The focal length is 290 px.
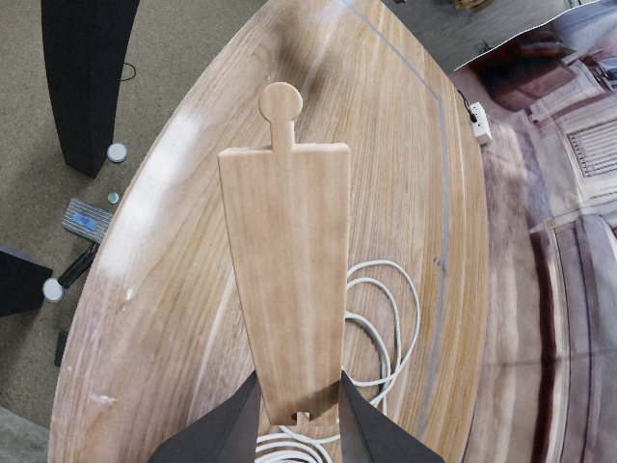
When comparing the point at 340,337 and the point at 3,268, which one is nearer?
the point at 340,337

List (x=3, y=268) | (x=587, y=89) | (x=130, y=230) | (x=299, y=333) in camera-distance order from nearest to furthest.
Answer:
(x=299, y=333)
(x=130, y=230)
(x=3, y=268)
(x=587, y=89)

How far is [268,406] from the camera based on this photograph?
132 millimetres

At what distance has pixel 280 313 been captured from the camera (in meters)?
0.104

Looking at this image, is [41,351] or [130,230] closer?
[130,230]

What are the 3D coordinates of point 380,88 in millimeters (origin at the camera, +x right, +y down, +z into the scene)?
(127, -254, 463)

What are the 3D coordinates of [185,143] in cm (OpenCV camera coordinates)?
(-10.9, -7.8, 23.5)

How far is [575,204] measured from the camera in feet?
1.541

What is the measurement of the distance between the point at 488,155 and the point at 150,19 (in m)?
1.630

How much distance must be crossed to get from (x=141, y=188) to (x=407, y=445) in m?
0.236

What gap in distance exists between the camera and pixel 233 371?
0.735 ft

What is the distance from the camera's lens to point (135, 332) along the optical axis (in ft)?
0.600

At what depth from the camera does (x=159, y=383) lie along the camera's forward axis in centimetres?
18.4

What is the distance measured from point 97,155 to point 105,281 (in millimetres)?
837

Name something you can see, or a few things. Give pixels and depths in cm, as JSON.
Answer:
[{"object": "flat wooden board", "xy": [278, 264], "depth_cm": 9.5}, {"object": "ethernet cable", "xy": [272, 458], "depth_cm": 20.7}, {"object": "white power outlet box", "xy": [480, 136], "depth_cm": 77.5}]

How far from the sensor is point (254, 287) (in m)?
0.099

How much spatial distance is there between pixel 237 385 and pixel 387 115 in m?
0.447

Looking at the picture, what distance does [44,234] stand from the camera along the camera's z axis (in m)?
0.713
